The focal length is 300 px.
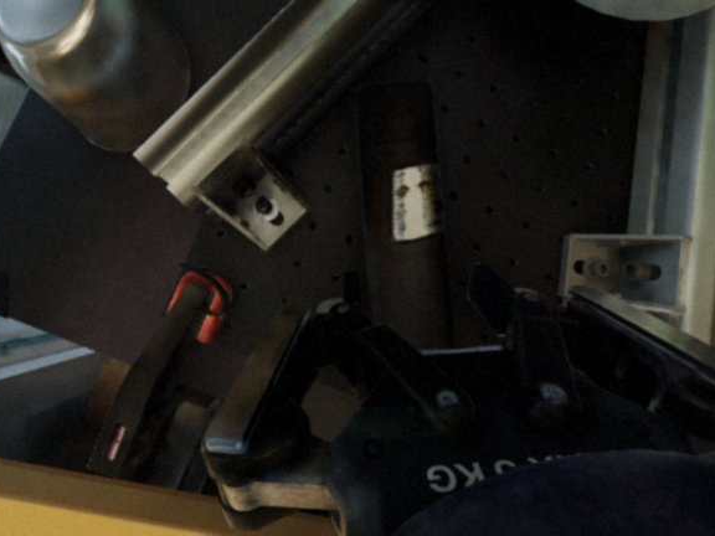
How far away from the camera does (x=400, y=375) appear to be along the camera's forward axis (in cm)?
7.9

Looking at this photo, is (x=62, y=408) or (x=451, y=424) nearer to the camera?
(x=451, y=424)

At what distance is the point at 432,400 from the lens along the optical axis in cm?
7.1

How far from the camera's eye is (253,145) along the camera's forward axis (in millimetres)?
149

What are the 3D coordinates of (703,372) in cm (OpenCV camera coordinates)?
(9.3, 2.8, 7.9)

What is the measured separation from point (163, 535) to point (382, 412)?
262 mm

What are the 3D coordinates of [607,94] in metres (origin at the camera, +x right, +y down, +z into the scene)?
(0.166, -0.115, 0.196)

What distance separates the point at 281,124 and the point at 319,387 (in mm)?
158

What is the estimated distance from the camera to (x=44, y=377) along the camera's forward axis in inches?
18.09

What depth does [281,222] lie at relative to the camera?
0.187 metres

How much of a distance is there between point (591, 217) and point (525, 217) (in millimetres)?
44

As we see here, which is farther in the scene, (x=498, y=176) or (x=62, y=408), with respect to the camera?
(x=62, y=408)

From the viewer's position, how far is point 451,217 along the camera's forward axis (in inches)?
7.50

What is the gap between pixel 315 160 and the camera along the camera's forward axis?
189 mm

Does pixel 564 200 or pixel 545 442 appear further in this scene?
pixel 564 200

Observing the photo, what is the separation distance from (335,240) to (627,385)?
148 millimetres

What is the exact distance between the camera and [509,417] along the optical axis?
0.073 meters
